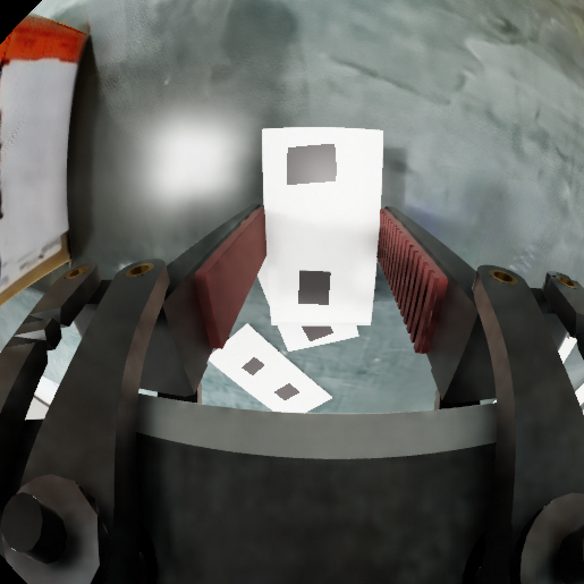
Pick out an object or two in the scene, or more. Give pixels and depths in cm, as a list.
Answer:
- white card (332, 166): 10.4 cm

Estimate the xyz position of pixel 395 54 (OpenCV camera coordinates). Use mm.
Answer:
(53, -132, 107)

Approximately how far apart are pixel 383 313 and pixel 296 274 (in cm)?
7.8

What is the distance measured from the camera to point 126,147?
14.4 centimetres

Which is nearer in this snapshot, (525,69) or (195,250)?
(195,250)

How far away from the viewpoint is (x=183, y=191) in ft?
0.506

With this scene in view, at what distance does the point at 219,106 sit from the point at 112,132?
3.16 inches

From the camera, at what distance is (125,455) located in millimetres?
18

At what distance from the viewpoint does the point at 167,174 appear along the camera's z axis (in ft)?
0.493

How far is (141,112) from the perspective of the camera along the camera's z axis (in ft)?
0.440

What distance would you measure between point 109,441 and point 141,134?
0.185 m

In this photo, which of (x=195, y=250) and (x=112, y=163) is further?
(x=112, y=163)

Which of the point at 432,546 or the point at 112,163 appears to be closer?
the point at 432,546

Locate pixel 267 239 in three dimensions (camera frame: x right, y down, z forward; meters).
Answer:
(-0.011, -0.023, 0.120)

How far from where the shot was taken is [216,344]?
67mm

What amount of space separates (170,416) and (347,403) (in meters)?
0.209

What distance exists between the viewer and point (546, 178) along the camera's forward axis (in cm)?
11.8

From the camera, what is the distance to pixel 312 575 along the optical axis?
0.012 meters
